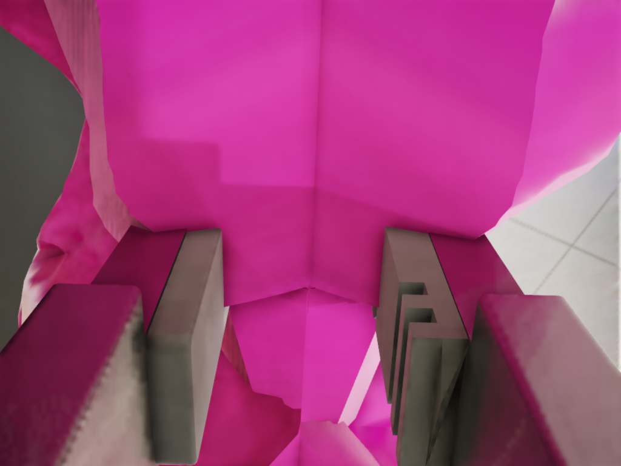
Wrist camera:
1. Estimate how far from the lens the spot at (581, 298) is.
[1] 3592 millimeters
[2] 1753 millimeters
[2] 1753 millimeters
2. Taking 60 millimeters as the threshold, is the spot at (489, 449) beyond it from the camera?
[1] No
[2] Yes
[1] No
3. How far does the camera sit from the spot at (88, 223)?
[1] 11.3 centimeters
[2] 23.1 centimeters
[1] 11.3 centimeters
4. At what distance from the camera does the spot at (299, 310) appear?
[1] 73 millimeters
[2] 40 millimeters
[1] 73 millimeters
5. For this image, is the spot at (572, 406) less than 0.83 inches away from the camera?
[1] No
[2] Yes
[1] No
